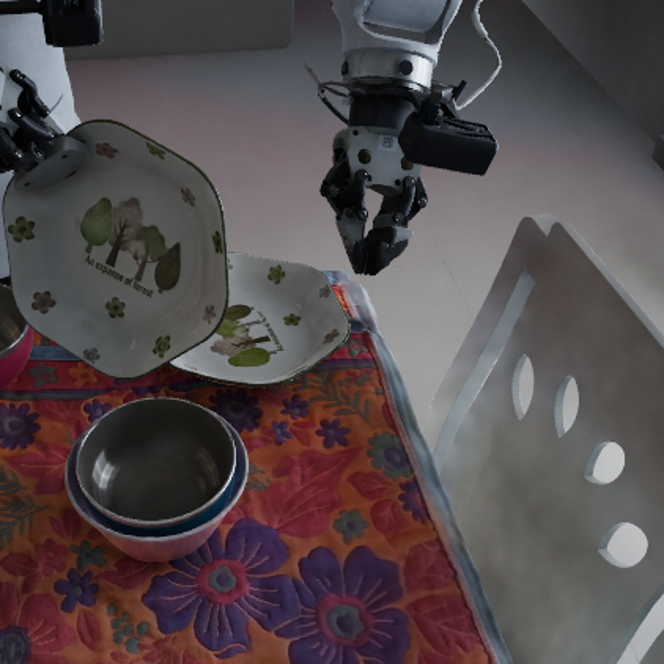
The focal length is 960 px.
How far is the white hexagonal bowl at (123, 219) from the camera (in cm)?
73.6
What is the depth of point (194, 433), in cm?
78.5
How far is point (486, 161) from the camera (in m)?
0.724
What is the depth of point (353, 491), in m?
0.797
